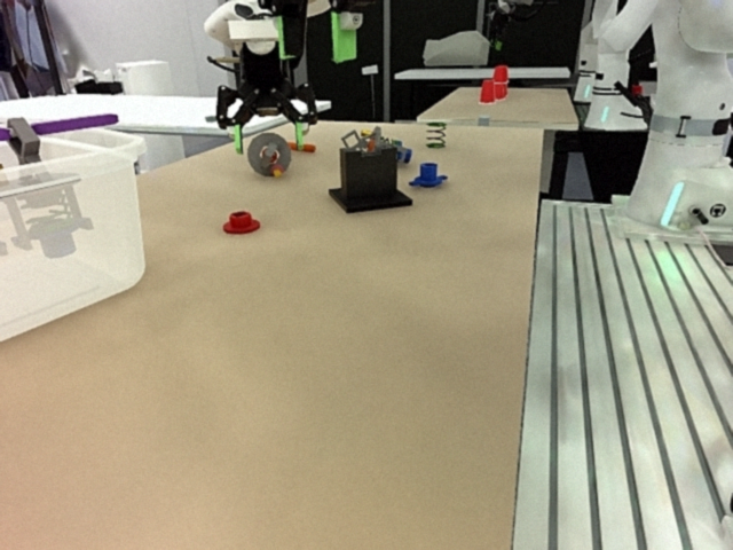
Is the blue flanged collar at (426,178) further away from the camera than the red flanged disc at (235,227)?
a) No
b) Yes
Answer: b)
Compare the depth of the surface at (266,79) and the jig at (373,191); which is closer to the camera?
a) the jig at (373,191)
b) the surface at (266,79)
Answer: a)
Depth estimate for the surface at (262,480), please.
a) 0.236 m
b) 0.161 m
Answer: a)
